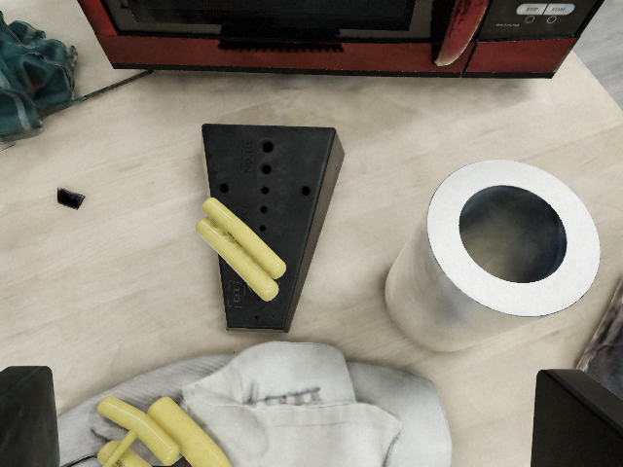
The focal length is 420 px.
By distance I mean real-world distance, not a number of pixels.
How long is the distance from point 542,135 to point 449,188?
27.3 centimetres

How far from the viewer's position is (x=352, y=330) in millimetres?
375

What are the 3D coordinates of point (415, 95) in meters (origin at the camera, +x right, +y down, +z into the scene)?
(0.119, -0.159, 0.478)

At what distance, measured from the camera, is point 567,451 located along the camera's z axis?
0.065m

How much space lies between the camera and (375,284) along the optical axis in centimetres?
39.1

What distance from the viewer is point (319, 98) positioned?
47.6 centimetres

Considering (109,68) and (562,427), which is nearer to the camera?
(562,427)

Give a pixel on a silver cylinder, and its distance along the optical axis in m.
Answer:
(503,254), 0.318 m

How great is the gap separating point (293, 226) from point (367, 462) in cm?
19.8

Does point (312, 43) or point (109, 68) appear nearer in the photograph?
point (312, 43)

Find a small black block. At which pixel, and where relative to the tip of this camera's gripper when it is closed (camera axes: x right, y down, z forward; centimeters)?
(75, 201), offset (-23.7, -6.5, 33.3)

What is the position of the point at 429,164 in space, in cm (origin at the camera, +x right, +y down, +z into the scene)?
(12.6, -7.3, 44.2)

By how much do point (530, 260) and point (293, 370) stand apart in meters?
0.196

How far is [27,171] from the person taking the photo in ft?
1.440

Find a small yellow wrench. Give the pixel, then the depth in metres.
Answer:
(143, 422), 0.308 metres

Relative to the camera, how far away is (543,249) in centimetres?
26.8

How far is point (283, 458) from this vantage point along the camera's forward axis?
311mm

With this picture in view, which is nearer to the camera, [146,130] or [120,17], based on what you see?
[120,17]

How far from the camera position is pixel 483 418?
1.136 ft

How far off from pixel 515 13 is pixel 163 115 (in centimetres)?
37.3
